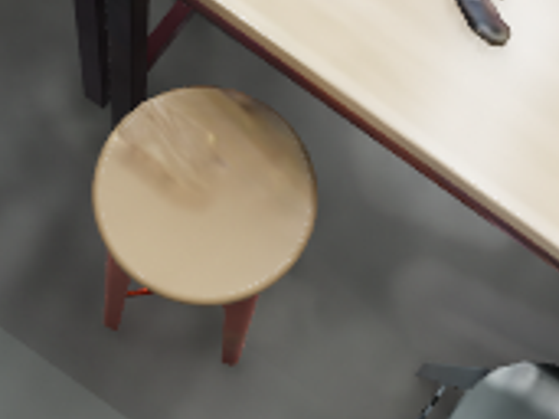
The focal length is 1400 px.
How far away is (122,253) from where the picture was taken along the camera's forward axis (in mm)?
2059

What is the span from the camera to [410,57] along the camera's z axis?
1.846m

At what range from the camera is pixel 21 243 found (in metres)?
2.726

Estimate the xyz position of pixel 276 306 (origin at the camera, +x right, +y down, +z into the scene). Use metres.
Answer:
(-0.007, 0.190, 2.751)

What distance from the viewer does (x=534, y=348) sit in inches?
109.66

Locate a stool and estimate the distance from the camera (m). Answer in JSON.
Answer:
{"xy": [223, 204], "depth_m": 2.092}

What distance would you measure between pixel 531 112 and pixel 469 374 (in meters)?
0.676

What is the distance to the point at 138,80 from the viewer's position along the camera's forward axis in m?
2.483

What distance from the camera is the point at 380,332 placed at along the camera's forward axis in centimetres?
276.1

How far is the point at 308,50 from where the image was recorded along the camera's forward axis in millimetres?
1834

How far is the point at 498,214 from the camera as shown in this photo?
1.836 metres

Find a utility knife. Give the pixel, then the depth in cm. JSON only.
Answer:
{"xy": [478, 11], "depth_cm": 184.2}

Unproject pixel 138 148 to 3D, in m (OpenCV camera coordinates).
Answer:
(-0.211, -0.090, 2.101)
